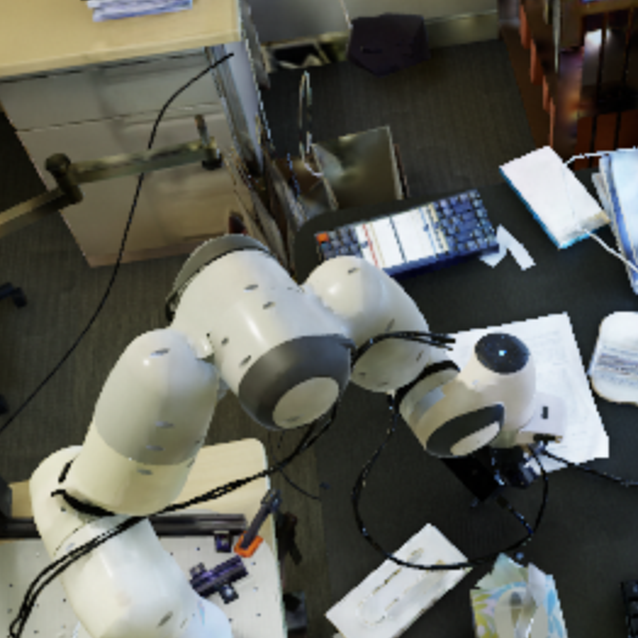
What depth would a depth sensor at the camera report for the keyboard at [468, 227]?
About 183 centimetres
The surface at [125, 529]: less than 50 centimetres from camera? Return a boolean.
False
farther from camera: the surface at [42, 13] than the white shallow tray at [366, 631]? Return a boolean.
True
Please estimate how far the white shallow tray at [366, 631] lies from the keyboard at [468, 227].
About 74 centimetres
From this vantage point, how far off is the surface at [403, 203]?
About 194 centimetres
